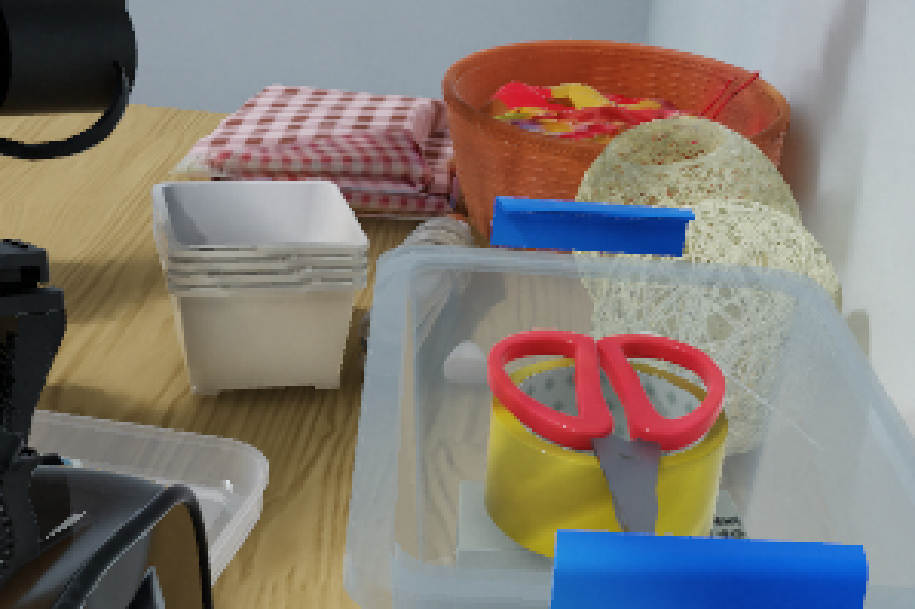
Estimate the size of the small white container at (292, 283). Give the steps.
Real span: about 9.4 cm
Opposite edges: (168, 289), (361, 289)
Span in pixels = 361 - 168 = 193 px
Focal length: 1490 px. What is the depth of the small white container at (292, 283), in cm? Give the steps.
Distance from the camera = focal length * real span / span in pixels = 1490 * 9.4 / 193 = 72.6 cm
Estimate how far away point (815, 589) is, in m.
0.380
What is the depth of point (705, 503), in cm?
54.4
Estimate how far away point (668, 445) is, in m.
0.529
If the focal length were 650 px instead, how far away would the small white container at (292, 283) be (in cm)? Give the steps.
Distance from the camera = focal length * real span / span in pixels = 650 * 9.4 / 193 = 31.7 cm
